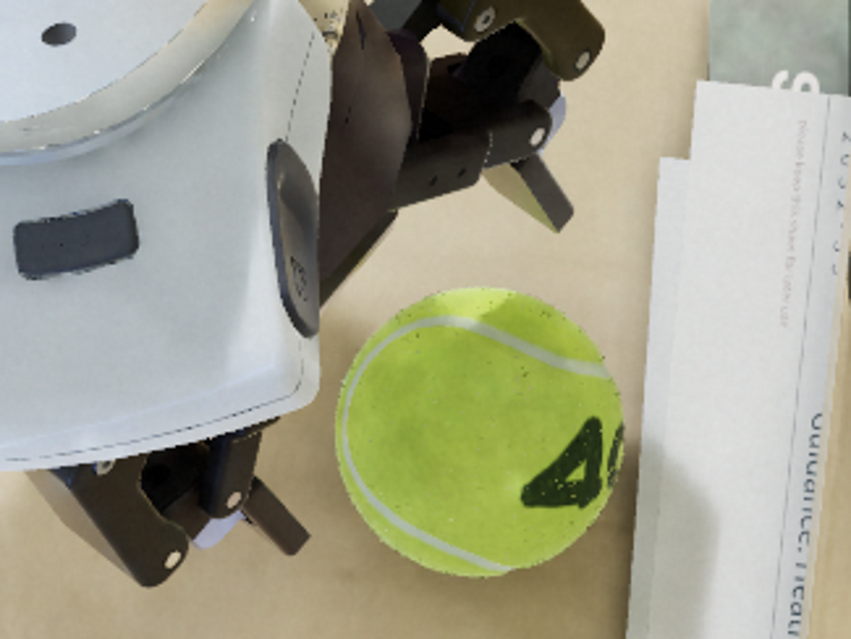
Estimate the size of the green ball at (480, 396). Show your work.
Real size ~ 6.6 cm
Edges: (480, 288), (480, 578)
Size in the image = 578 - 288 = 290 px
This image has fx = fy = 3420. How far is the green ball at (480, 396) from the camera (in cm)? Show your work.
Depth = focal length * real size / size in the image = 3420 * 6.6 / 290 = 77.8 cm
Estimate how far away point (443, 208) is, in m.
0.83
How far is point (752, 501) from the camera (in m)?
0.82
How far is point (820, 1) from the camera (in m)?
0.84
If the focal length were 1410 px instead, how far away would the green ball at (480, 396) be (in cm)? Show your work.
Depth = focal length * real size / size in the image = 1410 * 6.6 / 290 = 32.1 cm
